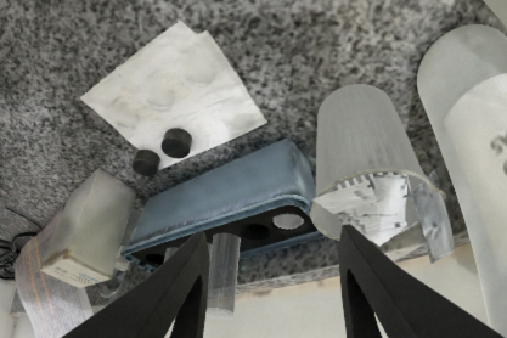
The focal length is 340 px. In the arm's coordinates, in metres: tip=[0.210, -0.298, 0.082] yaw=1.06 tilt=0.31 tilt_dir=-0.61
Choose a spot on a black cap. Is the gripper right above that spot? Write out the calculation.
Black cap: pixel (175, 136)
Where the gripper would land: (275, 34)
Gap right in the picture ≈ -0.082 m
Gap up in the picture ≈ -0.079 m
Picture right, in the arm's axes = (cos(yaw), sin(yaw)) = (cos(1.06), sin(1.06)) = (0.489, 0.872)
Picture up, in the arm's axes = (-sin(yaw), cos(yaw)) = (-0.872, 0.489)
Move = gap right · picture right + gap up · picture up = -0.082 · (0.489, 0.872) + (-0.079) · (-0.872, 0.489) = (0.029, -0.110) m
Target = tip + move = (0.210, -0.298) + (0.029, -0.110) = (0.239, -0.408) m
Length of the move = √(0.029² + (-0.110)²) = 0.114 m
Lined up (within 0.02 m)? 0.114 ≥ 0.02, so no
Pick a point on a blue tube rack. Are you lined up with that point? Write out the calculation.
Blue tube rack: pixel (243, 212)
Where the gripper would land: (275, 34)
Gap right in the picture ≈ -0.023 m
Gap up in the picture ≈ -0.098 m
Picture right, in the arm's axes = (cos(yaw), sin(yaw)) = (cos(1.06), sin(1.06)) = (0.489, 0.872)
Picture up, in the arm's axes = (-sin(yaw), cos(yaw)) = (-0.872, 0.489)
Move = gap right · picture right + gap up · picture up = -0.023 · (0.489, 0.872) + (-0.098) · (-0.872, 0.489) = (0.074, -0.068) m
Target = tip + move = (0.210, -0.298) + (0.074, -0.068) = (0.284, -0.366) m
Length of the move = √(0.074² + (-0.068)²) = 0.100 m
Lined up (within 0.02 m)? 0.100 ≥ 0.02, so no
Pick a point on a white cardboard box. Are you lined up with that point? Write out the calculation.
White cardboard box: pixel (95, 210)
Where the gripper would land: (275, 34)
Gap right in the picture ≈ -0.175 m
Gap up in the picture ≈ -0.140 m
Picture right, in the arm's axes = (cos(yaw), sin(yaw)) = (cos(1.06), sin(1.06)) = (0.489, 0.872)
Picture up, in the arm's axes = (-sin(yaw), cos(yaw)) = (-0.872, 0.489)
Move = gap right · picture right + gap up · picture up = -0.175 · (0.489, 0.872) + (-0.140) · (-0.872, 0.489) = (0.037, -0.221) m
Target = tip + move = (0.210, -0.298) + (0.037, -0.221) = (0.247, -0.519) m
Length of the move = √(0.037² + (-0.221)²) = 0.224 m
Lined up (within 0.02 m)? 0.224 ≥ 0.02, so no
